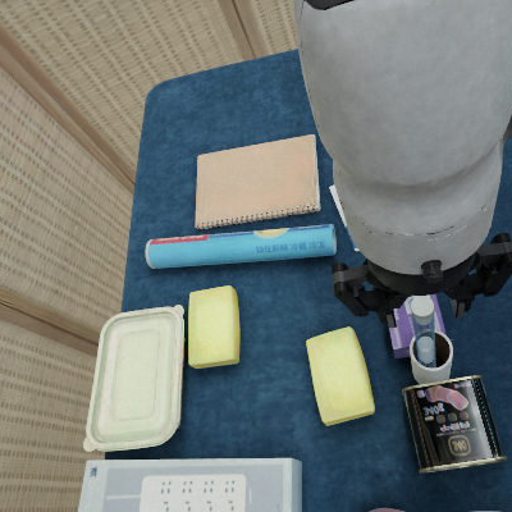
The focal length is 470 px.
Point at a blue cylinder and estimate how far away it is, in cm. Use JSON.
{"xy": [327, 246], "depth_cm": 67.5}
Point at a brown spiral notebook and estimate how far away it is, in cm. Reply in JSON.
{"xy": [270, 193], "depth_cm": 77.1}
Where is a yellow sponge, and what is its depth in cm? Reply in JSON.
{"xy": [343, 368], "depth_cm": 59.4}
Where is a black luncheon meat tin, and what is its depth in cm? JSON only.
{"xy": [458, 411], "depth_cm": 53.1}
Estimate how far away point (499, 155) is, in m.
0.231
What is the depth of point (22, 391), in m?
0.999
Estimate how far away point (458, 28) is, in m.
0.143
